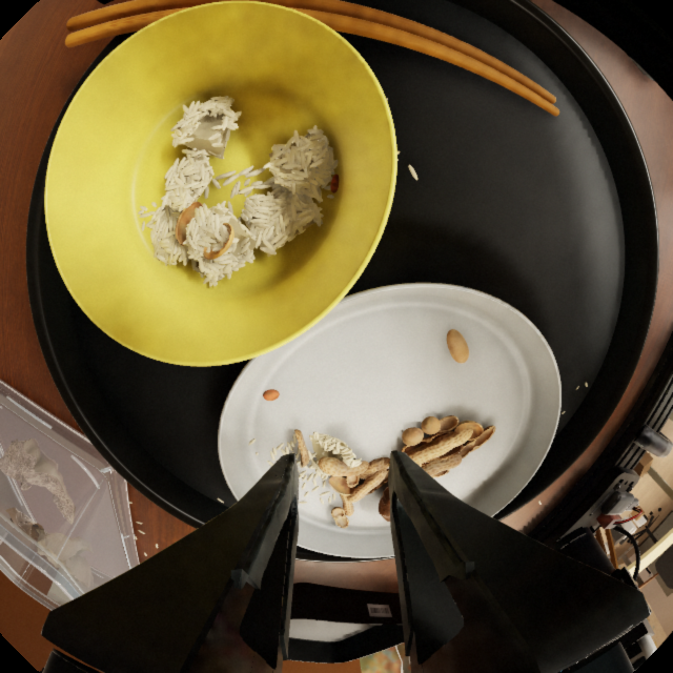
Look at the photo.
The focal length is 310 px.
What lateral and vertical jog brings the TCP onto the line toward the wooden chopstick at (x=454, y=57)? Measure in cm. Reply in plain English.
Needs 5 centimeters to the right and 15 centimeters up to point at the wooden chopstick at (x=454, y=57).
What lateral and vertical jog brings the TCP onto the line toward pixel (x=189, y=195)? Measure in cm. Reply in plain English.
Needs 6 centimeters to the left and 9 centimeters up to point at pixel (x=189, y=195).
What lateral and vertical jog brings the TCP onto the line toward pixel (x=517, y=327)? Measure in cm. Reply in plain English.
Needs 8 centimeters to the right and 3 centimeters up to point at pixel (x=517, y=327).
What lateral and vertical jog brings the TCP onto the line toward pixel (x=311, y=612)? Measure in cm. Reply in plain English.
Needs 2 centimeters to the left and 23 centimeters down to point at pixel (x=311, y=612).
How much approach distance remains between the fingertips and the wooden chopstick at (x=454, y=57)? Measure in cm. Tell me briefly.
That'd be 5 centimeters.
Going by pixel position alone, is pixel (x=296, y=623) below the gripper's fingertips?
Yes.
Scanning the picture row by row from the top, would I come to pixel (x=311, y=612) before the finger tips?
No.
